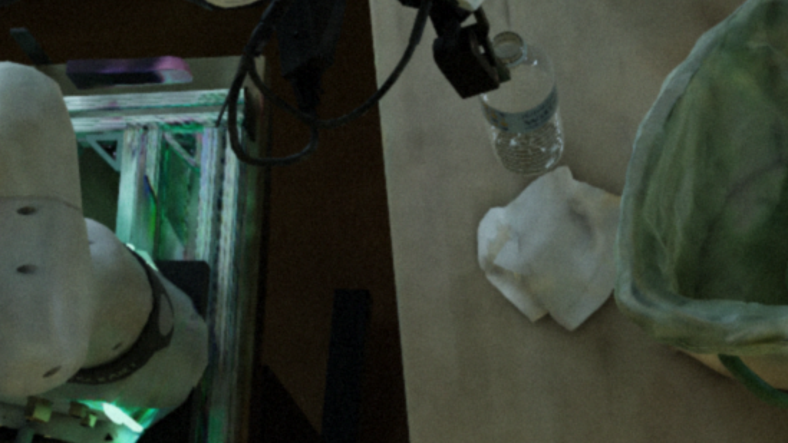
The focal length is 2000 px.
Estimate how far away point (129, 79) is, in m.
1.889
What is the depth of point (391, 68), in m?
1.736
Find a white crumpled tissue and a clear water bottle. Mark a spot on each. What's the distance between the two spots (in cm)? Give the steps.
White crumpled tissue: pixel (544, 244), depth ≈ 160.8 cm
Clear water bottle: pixel (521, 103), depth ≈ 153.3 cm
Difference across the image ≈ 11.4 cm
Depth difference = 160.8 − 153.3 = 7.5 cm
Distance = √(difference across the image² + depth difference²) = √(11.4² + 7.5²) = 13.6 cm
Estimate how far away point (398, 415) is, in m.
2.548
